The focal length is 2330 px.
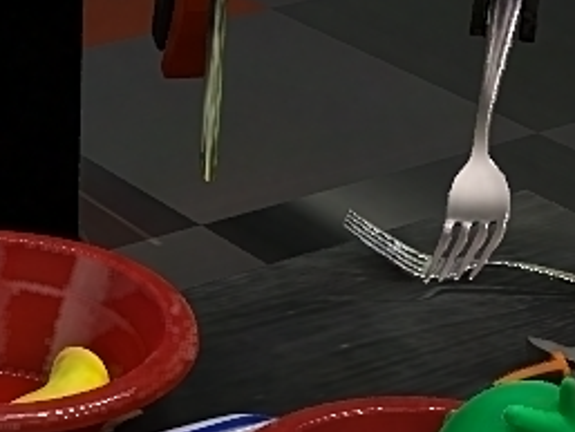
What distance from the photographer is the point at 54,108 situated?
4.378 ft

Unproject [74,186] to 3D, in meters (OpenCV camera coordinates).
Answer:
(-0.124, -0.017, 1.357)

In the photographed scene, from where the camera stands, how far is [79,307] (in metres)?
1.024

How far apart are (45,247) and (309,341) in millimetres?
134

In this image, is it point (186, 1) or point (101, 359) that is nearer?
point (101, 359)

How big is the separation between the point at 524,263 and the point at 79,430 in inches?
12.40

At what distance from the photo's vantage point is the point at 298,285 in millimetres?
1132

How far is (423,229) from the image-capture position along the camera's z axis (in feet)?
3.942

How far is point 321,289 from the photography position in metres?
1.130

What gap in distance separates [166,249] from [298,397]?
5.982 feet

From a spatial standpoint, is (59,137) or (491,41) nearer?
(491,41)

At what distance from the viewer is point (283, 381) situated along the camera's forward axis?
1042 mm

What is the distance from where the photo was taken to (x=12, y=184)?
1.344 m

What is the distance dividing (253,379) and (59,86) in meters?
0.343

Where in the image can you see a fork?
[475, 202]

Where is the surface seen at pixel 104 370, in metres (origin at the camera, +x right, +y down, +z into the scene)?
(-0.078, 0.066, 0.985)

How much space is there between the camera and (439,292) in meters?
1.136

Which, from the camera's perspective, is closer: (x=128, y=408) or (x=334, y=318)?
(x=128, y=408)
